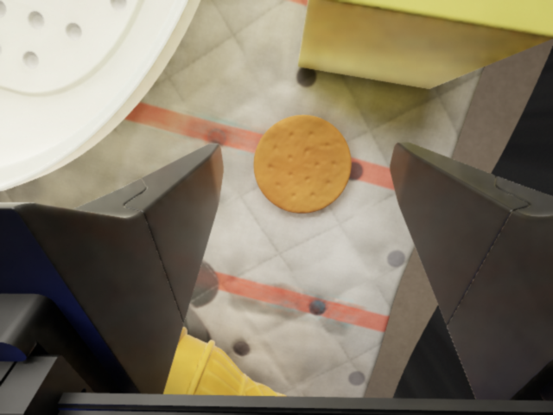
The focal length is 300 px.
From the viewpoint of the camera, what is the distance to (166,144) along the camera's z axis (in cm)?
14.0

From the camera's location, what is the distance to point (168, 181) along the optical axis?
7.1 centimetres

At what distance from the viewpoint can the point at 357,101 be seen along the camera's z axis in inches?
5.27

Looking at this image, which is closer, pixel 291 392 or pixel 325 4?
pixel 325 4

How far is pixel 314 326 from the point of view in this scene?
155 millimetres

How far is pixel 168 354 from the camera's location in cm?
7.3

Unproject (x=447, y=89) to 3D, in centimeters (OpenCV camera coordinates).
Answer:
(7.4, -5.1, 13.2)

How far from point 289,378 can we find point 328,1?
166 mm

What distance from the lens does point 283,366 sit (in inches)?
6.30

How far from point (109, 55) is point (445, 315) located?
0.512ft

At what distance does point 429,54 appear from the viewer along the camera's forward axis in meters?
0.092

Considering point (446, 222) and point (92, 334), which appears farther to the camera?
point (446, 222)

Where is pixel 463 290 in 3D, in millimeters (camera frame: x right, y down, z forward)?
(43, 19, 71)

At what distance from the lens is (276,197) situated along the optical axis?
0.452ft

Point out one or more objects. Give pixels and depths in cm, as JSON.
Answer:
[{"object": "flat round brown cookie", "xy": [299, 171], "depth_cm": 13.5}]

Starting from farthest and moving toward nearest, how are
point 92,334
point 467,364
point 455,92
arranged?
1. point 455,92
2. point 467,364
3. point 92,334

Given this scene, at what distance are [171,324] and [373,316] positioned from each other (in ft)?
0.370

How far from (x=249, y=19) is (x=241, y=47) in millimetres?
12
